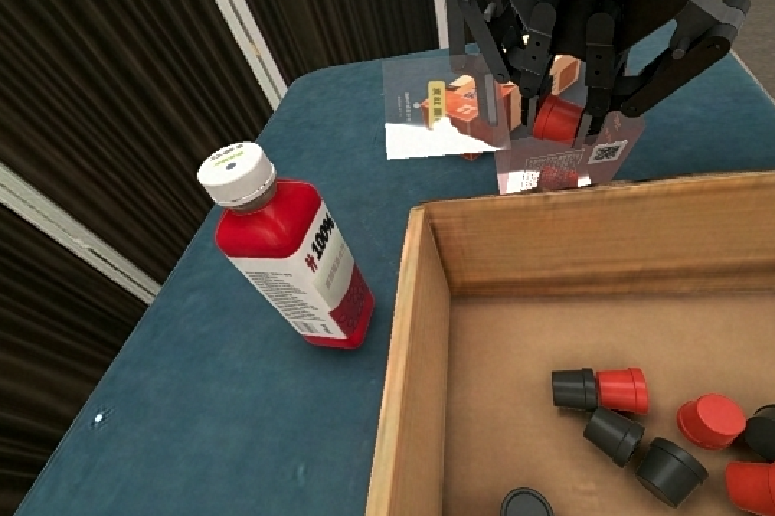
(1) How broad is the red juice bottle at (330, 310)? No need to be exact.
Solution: 7 cm
